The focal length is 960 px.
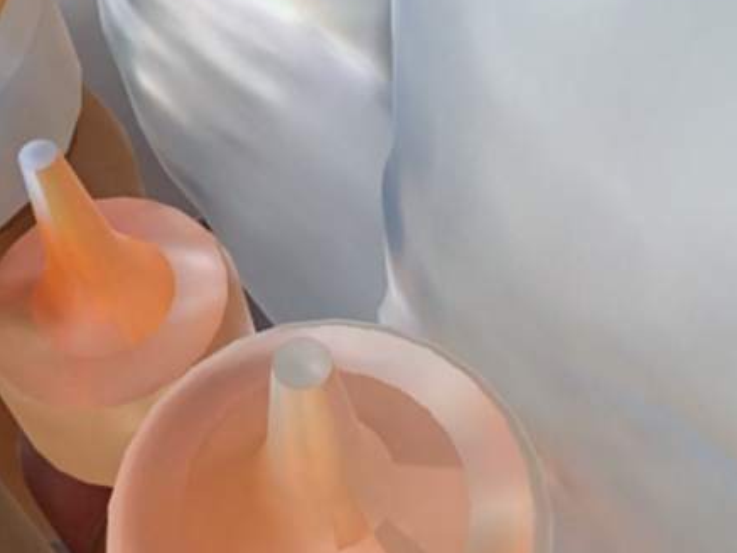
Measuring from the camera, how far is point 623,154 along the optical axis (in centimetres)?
11.5

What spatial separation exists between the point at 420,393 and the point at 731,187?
1.65 inches

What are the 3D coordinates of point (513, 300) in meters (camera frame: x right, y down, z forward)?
(0.022, 0.004, 0.145)

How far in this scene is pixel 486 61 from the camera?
0.402 ft

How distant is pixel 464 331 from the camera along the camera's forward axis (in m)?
0.16

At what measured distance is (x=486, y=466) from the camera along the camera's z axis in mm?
106

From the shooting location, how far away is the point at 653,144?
11.2 centimetres

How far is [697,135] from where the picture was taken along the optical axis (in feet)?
0.35

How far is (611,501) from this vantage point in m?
0.16

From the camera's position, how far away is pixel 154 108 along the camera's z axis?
0.744 ft

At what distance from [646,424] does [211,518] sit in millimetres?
71

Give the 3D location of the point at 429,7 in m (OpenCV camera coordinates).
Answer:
(0.008, -0.036, 0.129)

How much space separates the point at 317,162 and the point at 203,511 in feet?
0.41

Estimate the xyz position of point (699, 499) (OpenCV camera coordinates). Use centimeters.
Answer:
(4.9, 3.4, 14.7)

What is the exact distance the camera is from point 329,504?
3.54 inches

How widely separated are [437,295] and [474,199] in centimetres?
2.6

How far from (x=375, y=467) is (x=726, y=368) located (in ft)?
0.19
